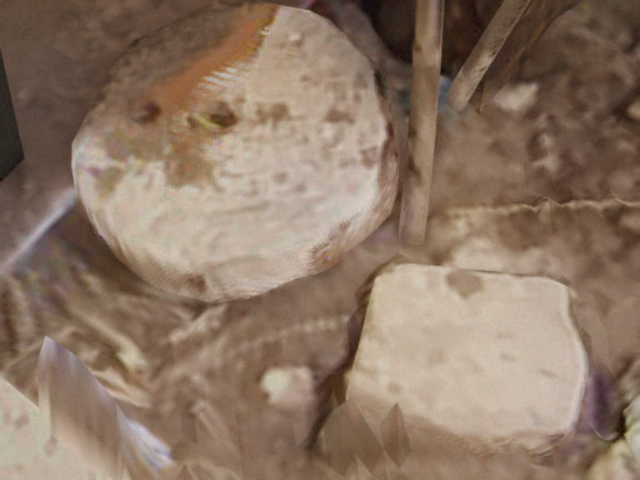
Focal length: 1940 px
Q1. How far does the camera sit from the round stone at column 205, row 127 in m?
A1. 1.80 meters

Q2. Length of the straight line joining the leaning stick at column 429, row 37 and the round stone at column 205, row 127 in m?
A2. 0.22 meters

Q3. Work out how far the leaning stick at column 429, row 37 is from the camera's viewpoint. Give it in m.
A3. 1.76 meters

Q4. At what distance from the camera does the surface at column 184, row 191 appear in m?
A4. 1.76 meters

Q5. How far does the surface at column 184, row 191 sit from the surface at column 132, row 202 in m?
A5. 0.05 meters

